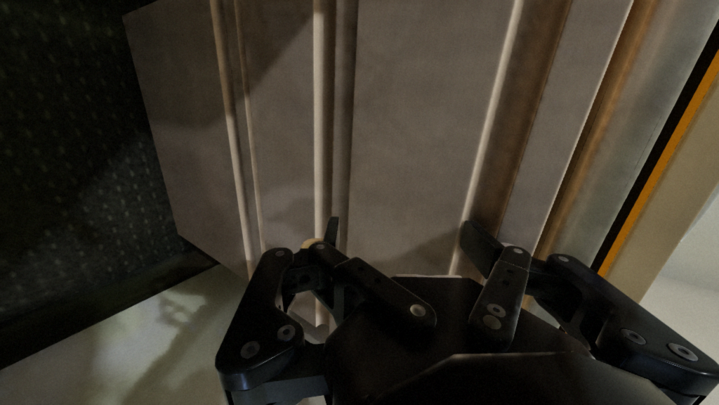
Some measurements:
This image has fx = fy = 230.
What's the spacing between the jaw tips and pixel 375,130? Reply in plain English. Answer: Right now, pixel 375,130 is 71 mm from the gripper tips.
Check the distance from my fingertips to pixel 190,368. Reply in plain English. Answer: Measured from the fingertips, pixel 190,368 is 397 mm away.
Find the distance between pixel 338,60 and the camera. Reply in plain English. Answer: The z-distance from the camera to pixel 338,60 is 179 mm.
